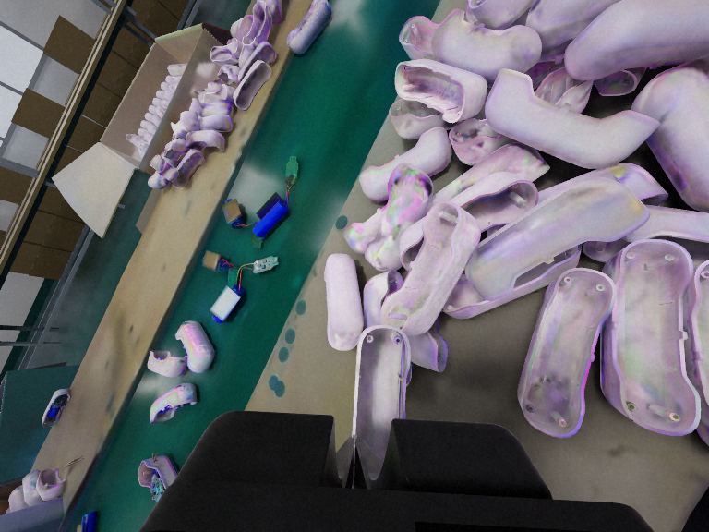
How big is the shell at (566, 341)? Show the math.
True size ≈ 9.5 cm
Edge pixels: (542, 432), (586, 268)
Apparent size = √((586 − 542)² + (432 − 268)²) = 170 px
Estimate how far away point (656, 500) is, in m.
0.136
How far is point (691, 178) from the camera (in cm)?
14.0
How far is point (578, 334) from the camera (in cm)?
16.6
